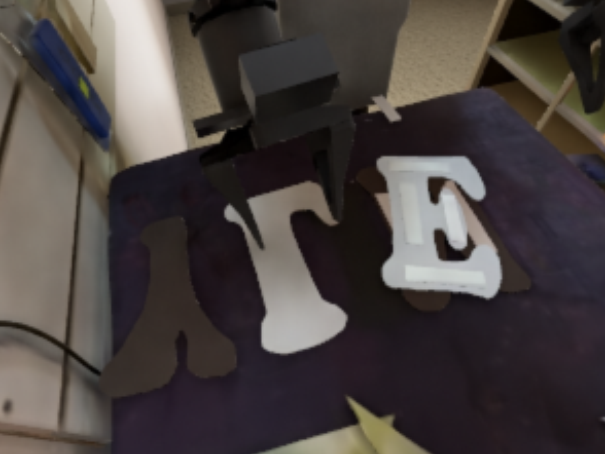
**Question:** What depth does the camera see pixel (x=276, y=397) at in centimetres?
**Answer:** About 27.0 centimetres

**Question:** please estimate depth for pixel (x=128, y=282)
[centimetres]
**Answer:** About 34.1 centimetres

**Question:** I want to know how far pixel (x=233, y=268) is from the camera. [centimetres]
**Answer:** About 34.8 centimetres

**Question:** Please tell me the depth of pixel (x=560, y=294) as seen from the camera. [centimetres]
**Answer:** About 32.0 centimetres

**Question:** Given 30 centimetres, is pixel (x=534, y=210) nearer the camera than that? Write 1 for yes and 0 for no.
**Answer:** 0

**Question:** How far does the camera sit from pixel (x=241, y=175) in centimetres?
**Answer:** About 42.9 centimetres

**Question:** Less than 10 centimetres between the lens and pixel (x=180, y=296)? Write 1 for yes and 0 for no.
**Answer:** 0

